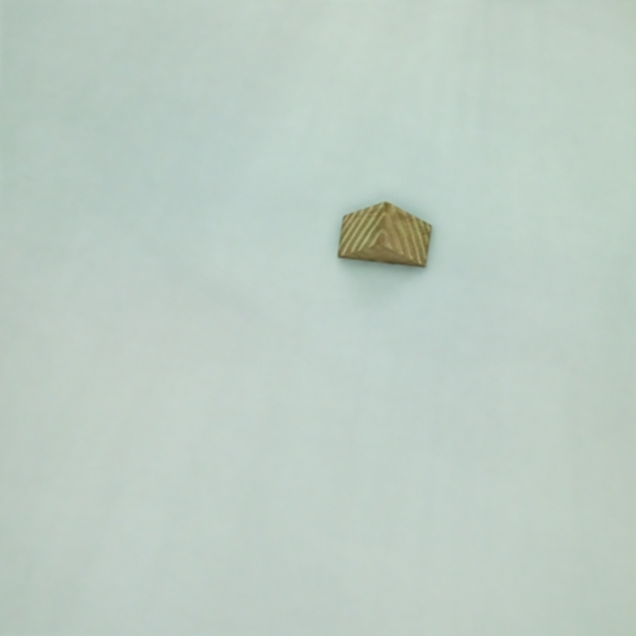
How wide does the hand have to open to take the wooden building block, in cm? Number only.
3.3
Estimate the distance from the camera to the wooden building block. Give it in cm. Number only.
71.1
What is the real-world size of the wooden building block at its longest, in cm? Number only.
4.7
